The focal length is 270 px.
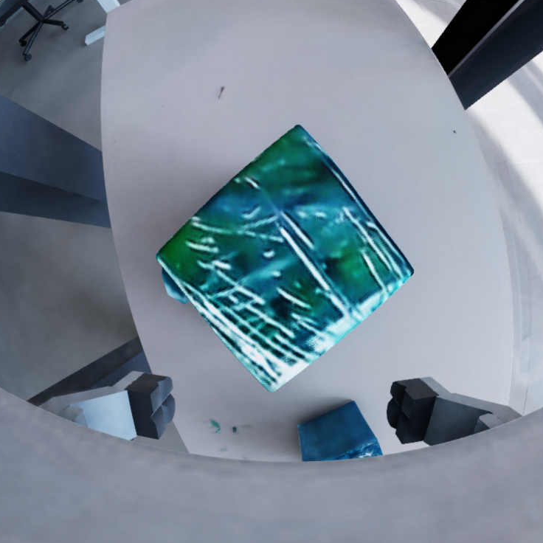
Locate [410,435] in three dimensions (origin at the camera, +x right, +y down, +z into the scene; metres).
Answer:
(0.044, 0.052, 0.066)

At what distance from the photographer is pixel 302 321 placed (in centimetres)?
11.2

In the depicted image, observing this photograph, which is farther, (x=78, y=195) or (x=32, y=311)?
(x=32, y=311)

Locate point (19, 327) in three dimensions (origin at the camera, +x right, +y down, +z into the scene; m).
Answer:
(-1.397, 0.303, 0.991)

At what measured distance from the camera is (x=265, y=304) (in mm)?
112

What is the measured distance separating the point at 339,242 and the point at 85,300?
1.205 m

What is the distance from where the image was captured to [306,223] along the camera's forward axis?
0.110 m

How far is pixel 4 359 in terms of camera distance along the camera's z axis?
3.317 ft

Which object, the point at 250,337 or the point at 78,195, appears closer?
the point at 250,337

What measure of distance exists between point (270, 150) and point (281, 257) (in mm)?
48

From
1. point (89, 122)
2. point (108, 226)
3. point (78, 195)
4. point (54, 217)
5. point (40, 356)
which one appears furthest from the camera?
point (40, 356)

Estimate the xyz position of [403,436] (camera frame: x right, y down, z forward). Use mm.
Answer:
(42, 53, 67)

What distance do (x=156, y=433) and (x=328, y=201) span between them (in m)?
0.109

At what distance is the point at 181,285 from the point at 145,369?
0.549m

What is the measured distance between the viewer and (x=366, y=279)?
0.362 feet

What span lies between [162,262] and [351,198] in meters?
0.087

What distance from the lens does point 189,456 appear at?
3.5 centimetres

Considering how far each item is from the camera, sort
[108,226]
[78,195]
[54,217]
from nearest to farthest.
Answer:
[78,195] → [54,217] → [108,226]

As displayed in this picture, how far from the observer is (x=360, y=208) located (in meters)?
0.109

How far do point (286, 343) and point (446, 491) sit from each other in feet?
0.302

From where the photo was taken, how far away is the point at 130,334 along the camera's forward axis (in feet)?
3.173

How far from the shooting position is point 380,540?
0.017m

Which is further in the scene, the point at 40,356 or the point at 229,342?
the point at 40,356
